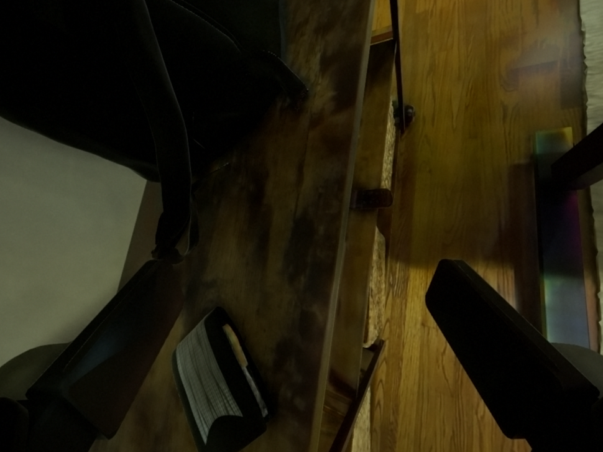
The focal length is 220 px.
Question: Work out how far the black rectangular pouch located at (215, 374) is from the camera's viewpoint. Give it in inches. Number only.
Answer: 8.0

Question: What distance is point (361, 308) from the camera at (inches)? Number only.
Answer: 18.9

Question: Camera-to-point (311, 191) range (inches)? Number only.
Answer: 9.0

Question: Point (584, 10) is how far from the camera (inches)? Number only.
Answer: 29.3

